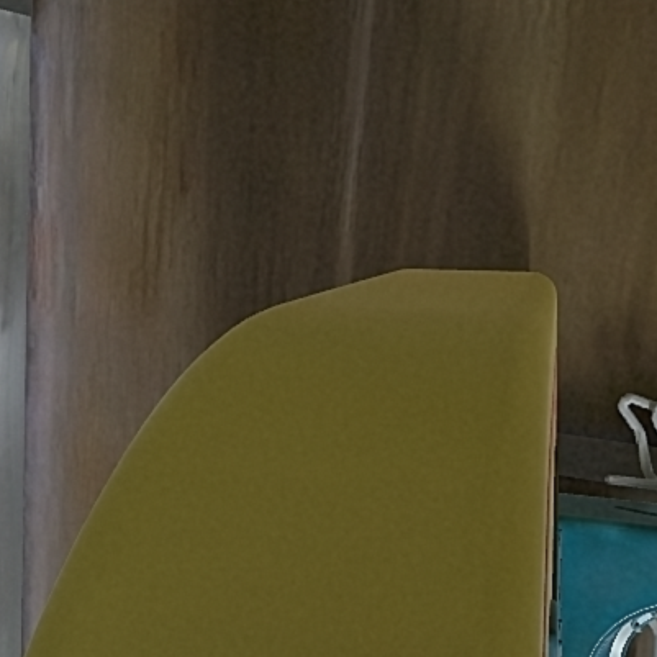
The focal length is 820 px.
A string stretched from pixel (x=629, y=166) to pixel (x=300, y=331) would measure 24 centimetres.
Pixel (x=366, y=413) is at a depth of 11 centimetres.
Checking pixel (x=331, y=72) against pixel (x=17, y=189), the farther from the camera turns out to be pixel (x=17, y=189).
